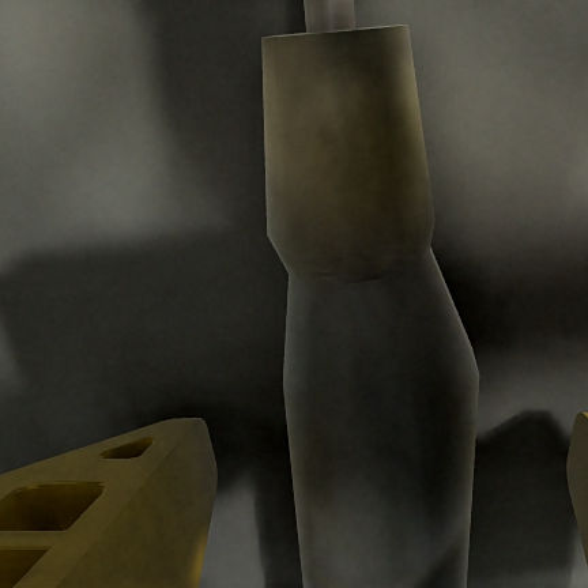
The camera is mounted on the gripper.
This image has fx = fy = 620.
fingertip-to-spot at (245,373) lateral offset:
Left 23 mm
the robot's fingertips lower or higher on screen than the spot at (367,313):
Lower
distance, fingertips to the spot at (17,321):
60 mm
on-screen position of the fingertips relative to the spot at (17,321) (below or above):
Below
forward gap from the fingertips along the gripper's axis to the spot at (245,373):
7 mm
